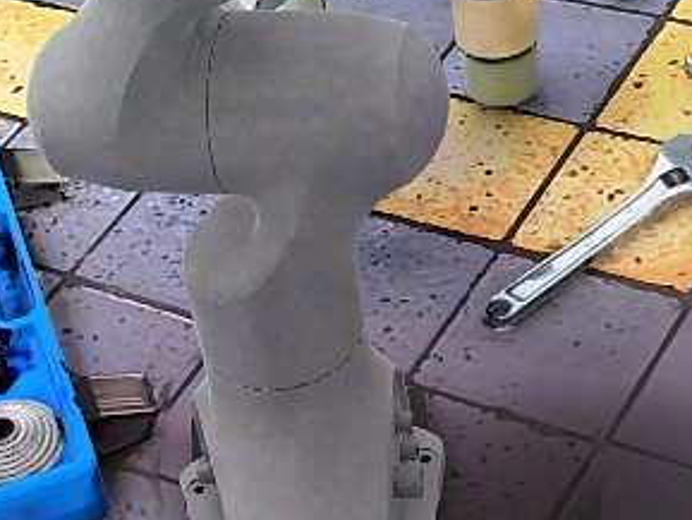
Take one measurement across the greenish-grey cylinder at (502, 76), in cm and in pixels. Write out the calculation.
Physical size ~ 6.2 cm
Edges: (464, 80), (541, 72)
Size in pixels = sqrt((541 - 464)**2 + (80 - 72)**2) = 77 px
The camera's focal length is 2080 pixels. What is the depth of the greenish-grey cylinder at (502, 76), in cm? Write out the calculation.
Distance = focal length * physical size / size in pixels = 2080 * 6.2 / 77 = 167.5 cm
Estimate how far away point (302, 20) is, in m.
1.200
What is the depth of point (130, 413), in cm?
152.0
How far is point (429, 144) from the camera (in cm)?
119.5
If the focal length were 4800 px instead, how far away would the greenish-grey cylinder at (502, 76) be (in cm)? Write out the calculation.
Distance = focal length * physical size / size in pixels = 4800 * 6.2 / 77 = 386.5 cm
